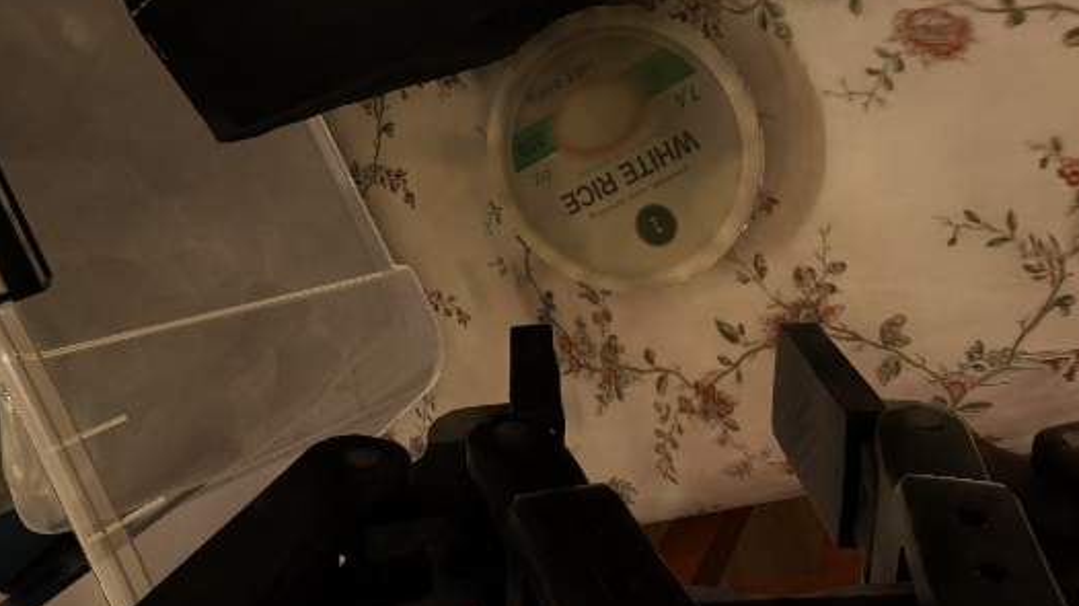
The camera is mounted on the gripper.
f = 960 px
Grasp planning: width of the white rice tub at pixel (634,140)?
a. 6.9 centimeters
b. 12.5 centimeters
b
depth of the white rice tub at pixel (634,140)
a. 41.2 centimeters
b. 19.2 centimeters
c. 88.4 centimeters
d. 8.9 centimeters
a
